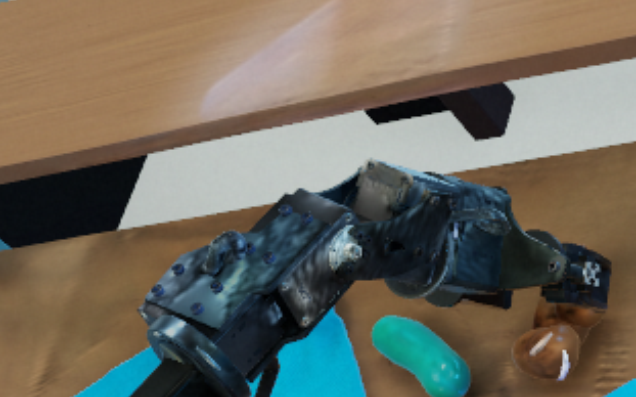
Need depth of the green toy cucumber @ column 422, row 353 from the camera. Answer in metres.
Around 0.880 metres.
What's the distance between point column 225, row 29 and the green toy cucumber @ column 422, row 353, in metres?
Around 0.215 metres.
Who's closer to the camera, point column 604, row 312 or point column 187, row 78?
Point column 604, row 312.
Estimate depth: point column 78, row 70. Answer in metres.
Around 1.029 metres.
Work out how far point column 140, row 254 is from the camera's viewpoint. Answer in metres.
Around 1.119 metres.
